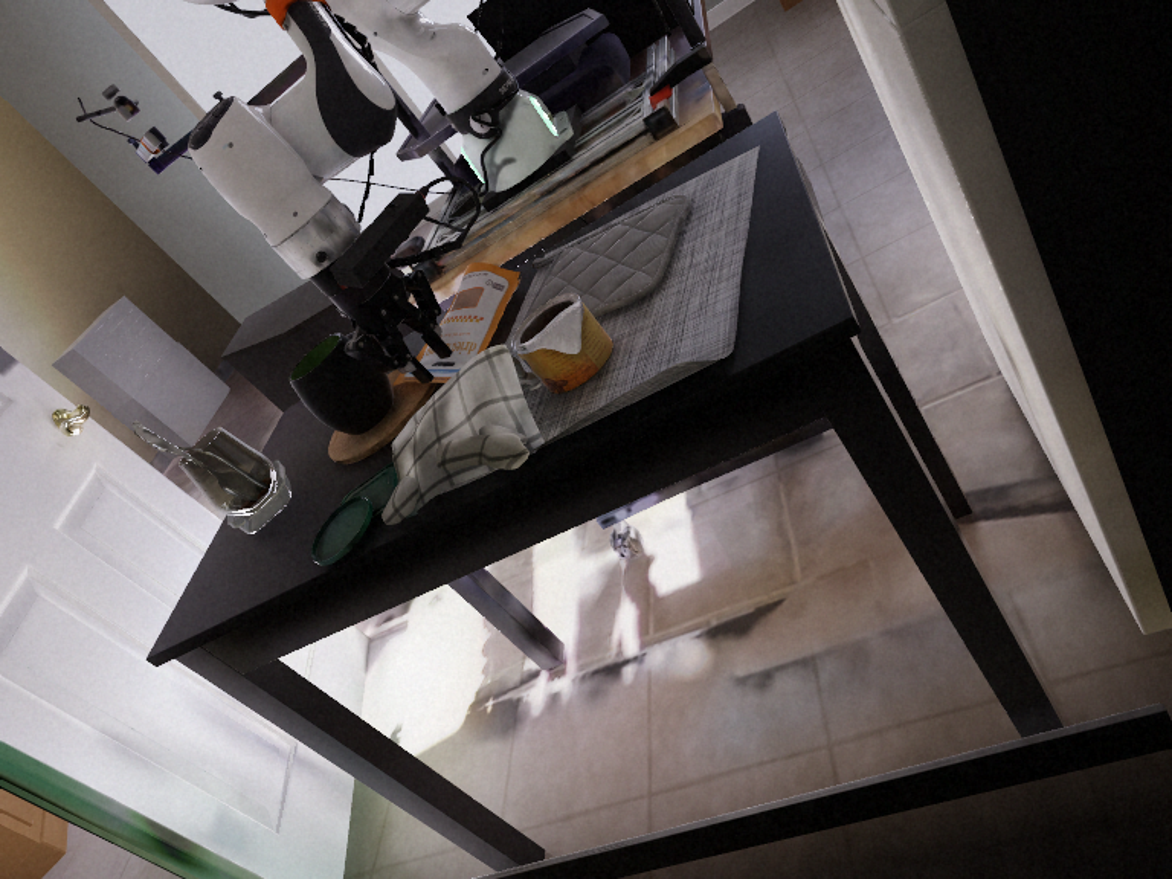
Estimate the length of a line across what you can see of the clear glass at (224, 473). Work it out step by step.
Real span: about 8.4 cm
Edges: (203, 495), (251, 447)
Apparent span = sqrt((251 - 203)^2 + (495 - 447)^2) = 68 px
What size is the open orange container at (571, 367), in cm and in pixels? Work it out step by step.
Real span: about 8.1 cm
Edges: (532, 371), (594, 317)
Apparent span = sqrt((594 - 532)^2 + (371 - 317)^2) = 82 px
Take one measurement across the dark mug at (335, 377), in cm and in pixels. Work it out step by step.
Real span: about 13.5 cm
Edges: (311, 348), (376, 425)
Apparent span = sqrt((376 - 311)^2 + (425 - 348)^2) = 101 px
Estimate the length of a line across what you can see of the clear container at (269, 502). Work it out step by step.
Real span: about 8.7 cm
Edges: (241, 529), (285, 476)
Apparent span = sqrt((285 - 241)^2 + (529 - 476)^2) = 69 px
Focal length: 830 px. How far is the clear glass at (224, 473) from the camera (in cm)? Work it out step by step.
Distance = focal length * real span / apparent span = 830 * 8.4 / 68 = 102.5 cm
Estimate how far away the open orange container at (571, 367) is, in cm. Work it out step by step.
Distance = focal length * real span / apparent span = 830 * 8.1 / 82 = 82.0 cm
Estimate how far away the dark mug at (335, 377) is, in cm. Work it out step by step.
Distance = focal length * real span / apparent span = 830 * 13.5 / 101 = 110.9 cm
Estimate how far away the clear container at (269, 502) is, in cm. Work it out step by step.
Distance = focal length * real span / apparent span = 830 * 8.7 / 69 = 104.7 cm
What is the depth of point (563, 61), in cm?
152.0
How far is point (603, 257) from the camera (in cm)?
100.3
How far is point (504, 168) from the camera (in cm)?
132.9
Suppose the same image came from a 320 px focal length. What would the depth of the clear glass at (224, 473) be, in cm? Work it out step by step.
Distance = focal length * real span / apparent span = 320 * 8.4 / 68 = 39.5 cm
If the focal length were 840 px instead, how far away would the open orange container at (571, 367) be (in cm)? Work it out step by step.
Distance = focal length * real span / apparent span = 840 * 8.1 / 82 = 83.0 cm
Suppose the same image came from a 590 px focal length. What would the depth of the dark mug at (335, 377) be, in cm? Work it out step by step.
Distance = focal length * real span / apparent span = 590 * 13.5 / 101 = 78.9 cm
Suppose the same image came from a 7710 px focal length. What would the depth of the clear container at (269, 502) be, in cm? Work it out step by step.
Distance = focal length * real span / apparent span = 7710 * 8.7 / 69 = 972.1 cm
